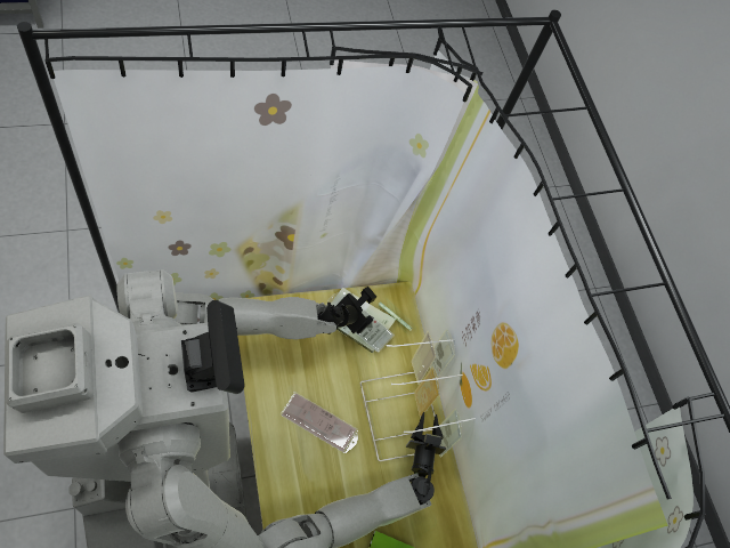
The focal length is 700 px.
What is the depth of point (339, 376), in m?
2.188
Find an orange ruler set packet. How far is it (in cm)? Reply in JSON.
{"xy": [431, 388], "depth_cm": 197.2}
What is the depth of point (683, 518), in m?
1.140
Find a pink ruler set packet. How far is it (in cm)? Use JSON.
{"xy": [318, 419], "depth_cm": 210.5}
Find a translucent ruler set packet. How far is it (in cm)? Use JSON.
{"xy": [426, 352], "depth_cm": 203.2}
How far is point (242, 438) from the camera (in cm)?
278.2
